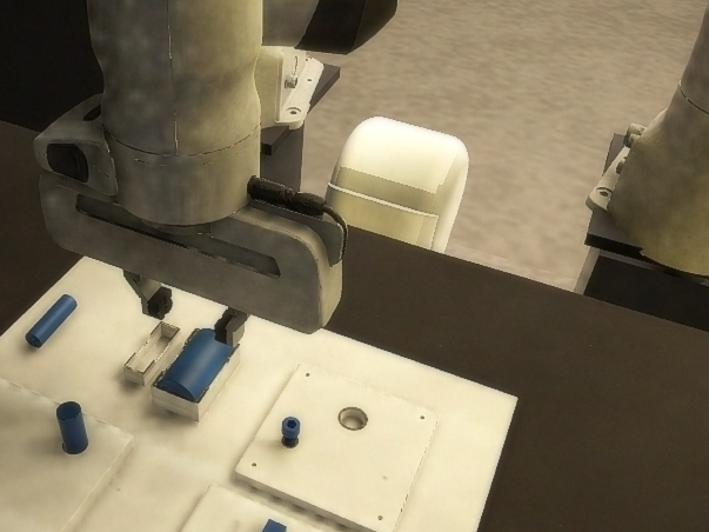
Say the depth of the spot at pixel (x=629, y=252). 75.8 centimetres.
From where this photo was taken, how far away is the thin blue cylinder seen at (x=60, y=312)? 60.2 centimetres.
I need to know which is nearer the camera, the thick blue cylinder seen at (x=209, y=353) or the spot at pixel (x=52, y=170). The spot at pixel (x=52, y=170).
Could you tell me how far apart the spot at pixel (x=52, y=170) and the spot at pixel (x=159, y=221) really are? 8.1 centimetres.
